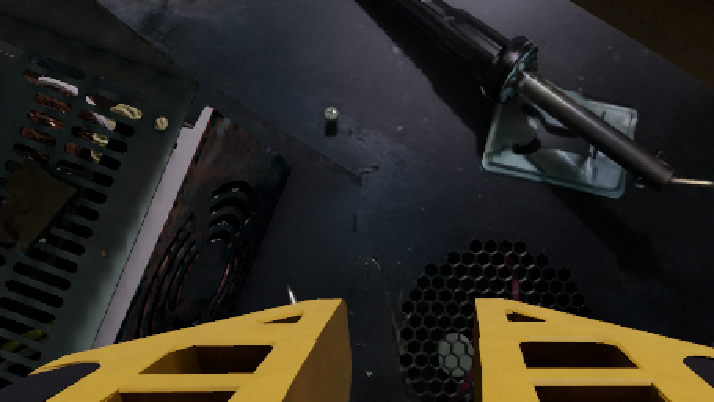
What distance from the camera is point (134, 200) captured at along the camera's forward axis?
17.8cm

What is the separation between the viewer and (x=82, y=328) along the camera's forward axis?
17.6 cm

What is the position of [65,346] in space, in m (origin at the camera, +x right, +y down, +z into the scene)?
(-0.076, 0.039, 0.176)

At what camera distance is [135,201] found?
0.584ft

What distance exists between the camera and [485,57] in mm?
227

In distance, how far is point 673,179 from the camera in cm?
20.4

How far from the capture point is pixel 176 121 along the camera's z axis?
0.587ft

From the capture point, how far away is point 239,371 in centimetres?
7.0

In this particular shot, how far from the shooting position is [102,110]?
182mm

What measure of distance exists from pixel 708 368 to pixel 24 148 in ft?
0.90

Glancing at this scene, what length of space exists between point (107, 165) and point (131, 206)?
0.02m

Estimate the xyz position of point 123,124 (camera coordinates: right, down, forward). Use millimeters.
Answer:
(-65, -21, 188)
